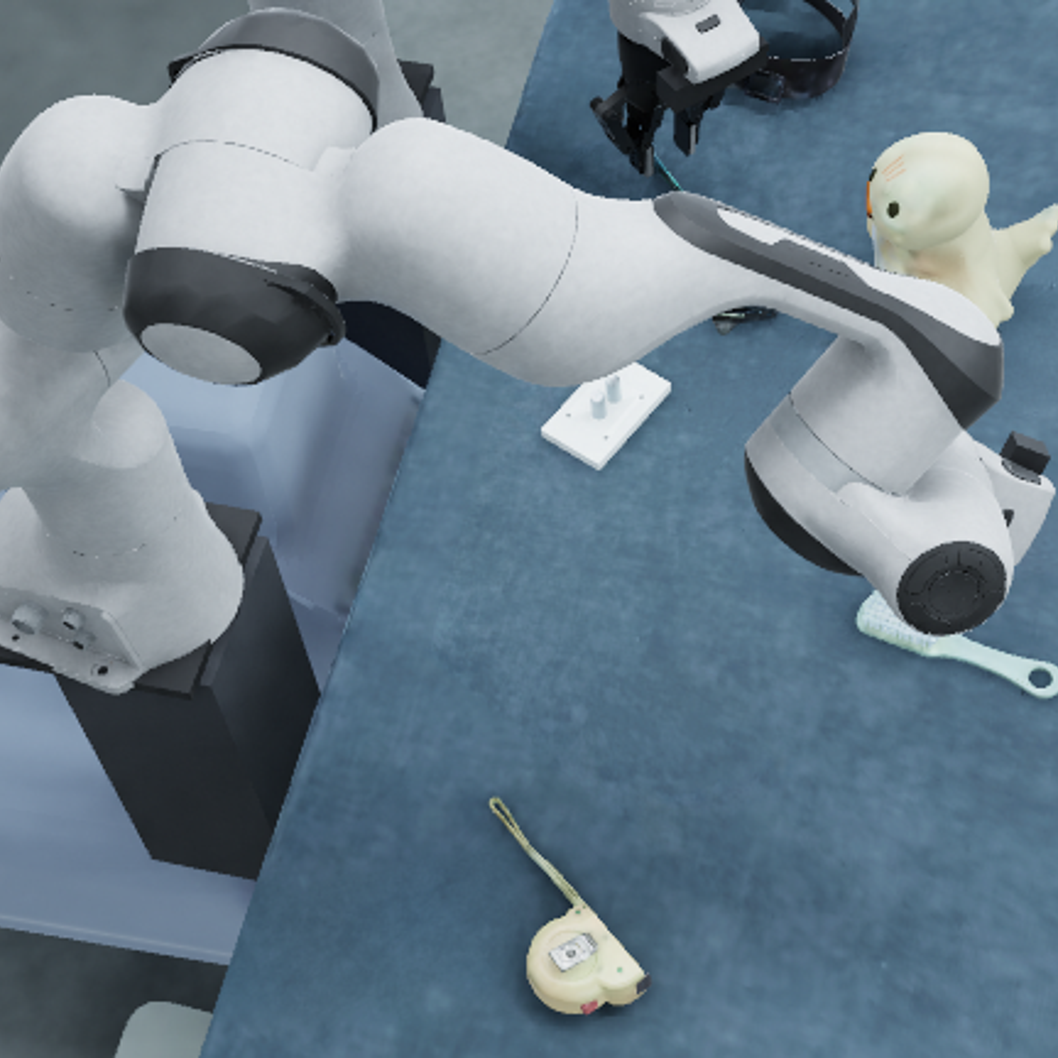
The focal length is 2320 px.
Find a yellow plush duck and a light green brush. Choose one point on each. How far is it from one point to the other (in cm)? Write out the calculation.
Yellow plush duck: pixel (926, 211), depth ≈ 180.7 cm
Light green brush: pixel (904, 637), depth ≈ 179.1 cm
Offset across the image ≈ 33.2 cm
Depth offset = 180.7 - 179.1 = 1.6 cm
Total distance = sqrt(offset across the image^2 + depth offset^2) = sqrt(33.2^2 + 1.6^2) = 33.2 cm
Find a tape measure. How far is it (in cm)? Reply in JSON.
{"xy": [566, 946], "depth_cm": 163.2}
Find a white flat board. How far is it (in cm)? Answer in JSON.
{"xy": [593, 417], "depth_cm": 191.0}
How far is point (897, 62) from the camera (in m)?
2.129
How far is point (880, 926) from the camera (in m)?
1.673
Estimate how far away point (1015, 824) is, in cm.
171.3
